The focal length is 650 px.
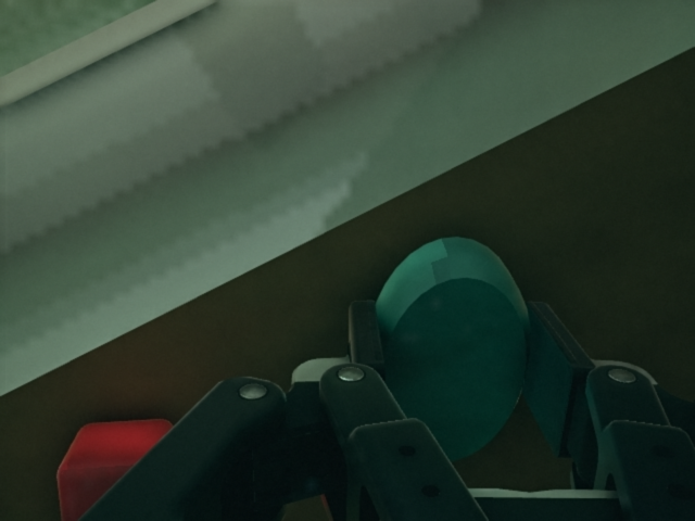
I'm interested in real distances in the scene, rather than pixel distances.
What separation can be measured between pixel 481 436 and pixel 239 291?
2.95 inches

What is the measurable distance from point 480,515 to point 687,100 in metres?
0.152

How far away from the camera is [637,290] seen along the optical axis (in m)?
0.196

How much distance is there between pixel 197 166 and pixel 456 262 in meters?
0.108

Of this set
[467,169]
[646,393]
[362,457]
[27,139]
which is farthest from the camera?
[467,169]

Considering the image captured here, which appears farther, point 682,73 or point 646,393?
point 682,73

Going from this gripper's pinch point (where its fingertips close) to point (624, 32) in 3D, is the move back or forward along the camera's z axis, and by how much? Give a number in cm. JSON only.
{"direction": "back", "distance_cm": 12.2}

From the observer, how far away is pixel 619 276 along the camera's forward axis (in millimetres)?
194

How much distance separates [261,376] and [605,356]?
10.5 centimetres

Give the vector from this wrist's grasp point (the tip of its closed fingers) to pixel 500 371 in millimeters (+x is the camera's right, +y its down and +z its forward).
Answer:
(12, 8, -13)

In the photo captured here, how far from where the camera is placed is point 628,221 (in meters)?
0.191

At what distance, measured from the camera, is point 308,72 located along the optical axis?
0.154 feet

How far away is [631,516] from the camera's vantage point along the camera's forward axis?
0.087 meters

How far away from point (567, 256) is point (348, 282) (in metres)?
0.065

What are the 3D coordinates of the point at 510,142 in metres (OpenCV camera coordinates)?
(0.045, -0.033, 0.181)

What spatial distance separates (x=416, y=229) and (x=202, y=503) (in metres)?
0.106

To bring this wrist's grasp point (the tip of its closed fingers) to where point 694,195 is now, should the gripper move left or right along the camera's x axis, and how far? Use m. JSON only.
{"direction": "right", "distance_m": 0.077}

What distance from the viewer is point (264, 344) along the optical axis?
184 millimetres

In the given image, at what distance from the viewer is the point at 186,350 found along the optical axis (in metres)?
0.181

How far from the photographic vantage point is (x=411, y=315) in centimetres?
15.1

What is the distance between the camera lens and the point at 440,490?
0.086 meters

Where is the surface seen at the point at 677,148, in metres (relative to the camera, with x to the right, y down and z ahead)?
(0.095, -0.032, 0.188)

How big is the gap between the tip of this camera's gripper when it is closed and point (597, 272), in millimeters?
56

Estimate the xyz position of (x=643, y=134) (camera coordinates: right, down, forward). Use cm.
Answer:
(8.4, -3.6, 18.6)

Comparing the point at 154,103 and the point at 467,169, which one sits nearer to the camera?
the point at 154,103

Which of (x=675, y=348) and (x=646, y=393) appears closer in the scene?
(x=646, y=393)

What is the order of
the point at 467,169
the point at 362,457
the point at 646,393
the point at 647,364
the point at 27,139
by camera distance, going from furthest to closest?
the point at 647,364 > the point at 467,169 > the point at 646,393 > the point at 362,457 > the point at 27,139
